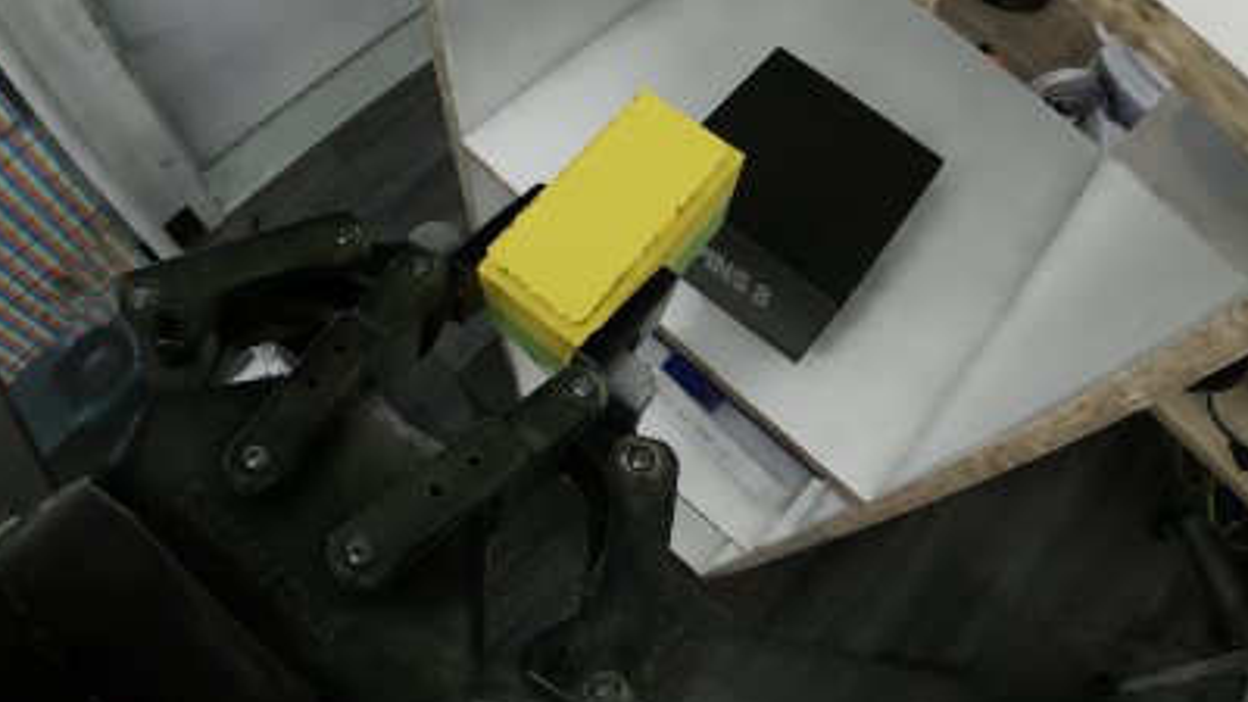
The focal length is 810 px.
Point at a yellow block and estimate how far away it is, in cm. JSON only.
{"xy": [653, 198], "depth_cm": 18.6}
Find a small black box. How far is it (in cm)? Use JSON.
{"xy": [784, 326], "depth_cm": 37.7}
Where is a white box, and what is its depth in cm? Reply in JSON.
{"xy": [769, 463], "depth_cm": 60.6}
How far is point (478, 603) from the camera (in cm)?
12.9
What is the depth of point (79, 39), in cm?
95.3
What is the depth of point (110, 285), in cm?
123.8
